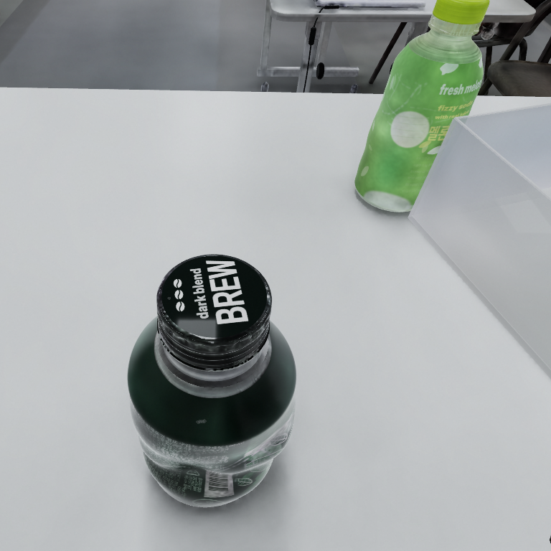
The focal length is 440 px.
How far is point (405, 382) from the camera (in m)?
0.267
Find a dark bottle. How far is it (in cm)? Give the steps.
Position in the image: (228, 453)
Endpoints: (129, 409), (294, 415)
Size in the image = √((294 - 129)² + (415 - 409)²) = 165 px
Real size ≈ 6.5 cm
Distance = focal length · real size / size in the image = 440 · 6.5 / 165 = 17.3 cm
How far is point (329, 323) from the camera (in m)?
0.295
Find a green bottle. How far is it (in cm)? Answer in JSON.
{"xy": [407, 151], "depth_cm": 32.4}
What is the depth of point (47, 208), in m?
0.371
